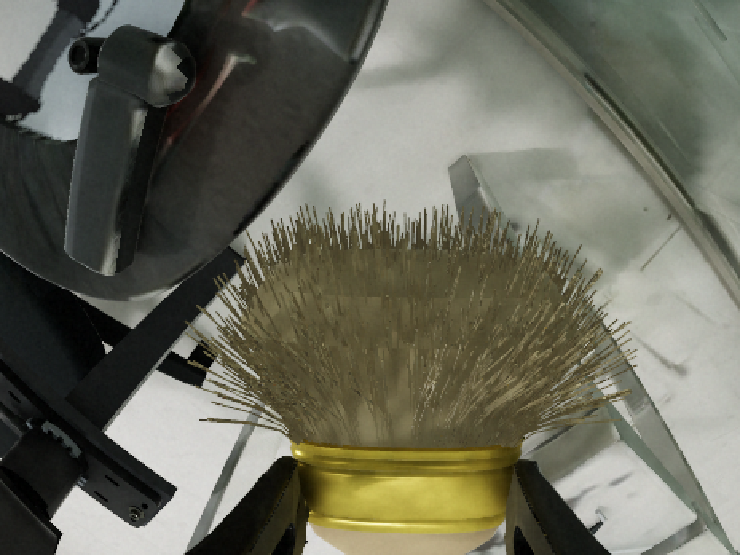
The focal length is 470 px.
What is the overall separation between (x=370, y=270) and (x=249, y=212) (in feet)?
0.61

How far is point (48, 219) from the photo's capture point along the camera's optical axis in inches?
10.29

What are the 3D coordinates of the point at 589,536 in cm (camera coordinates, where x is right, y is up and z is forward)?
(3.5, -4.3, 6.2)

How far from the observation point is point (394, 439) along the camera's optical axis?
0.280ft

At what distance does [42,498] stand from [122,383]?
0.501 ft

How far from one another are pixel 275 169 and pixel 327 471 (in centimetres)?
17.6

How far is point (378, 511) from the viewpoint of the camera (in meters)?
0.09

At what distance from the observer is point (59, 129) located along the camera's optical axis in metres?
0.24

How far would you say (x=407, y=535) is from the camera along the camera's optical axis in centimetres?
9.8

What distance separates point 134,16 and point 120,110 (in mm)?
68

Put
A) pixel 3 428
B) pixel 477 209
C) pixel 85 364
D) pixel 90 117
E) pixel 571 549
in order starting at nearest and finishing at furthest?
pixel 571 549
pixel 90 117
pixel 477 209
pixel 85 364
pixel 3 428

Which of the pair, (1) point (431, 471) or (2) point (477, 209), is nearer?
(1) point (431, 471)

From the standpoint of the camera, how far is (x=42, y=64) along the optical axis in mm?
226

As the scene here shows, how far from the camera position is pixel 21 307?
0.44 metres

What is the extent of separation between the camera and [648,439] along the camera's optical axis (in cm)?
41.0

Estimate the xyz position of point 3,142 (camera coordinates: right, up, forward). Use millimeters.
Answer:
(-254, 88, 243)

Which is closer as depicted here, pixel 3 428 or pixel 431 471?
pixel 431 471
